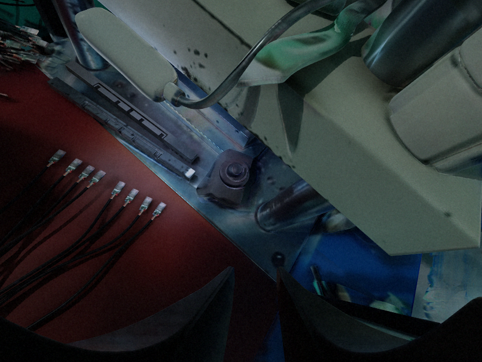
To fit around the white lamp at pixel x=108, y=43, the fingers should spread 3cm.
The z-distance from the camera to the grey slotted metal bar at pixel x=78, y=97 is 28cm.
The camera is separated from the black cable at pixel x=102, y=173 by 26cm.
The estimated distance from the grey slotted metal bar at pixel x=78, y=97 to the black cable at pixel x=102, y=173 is 11cm.
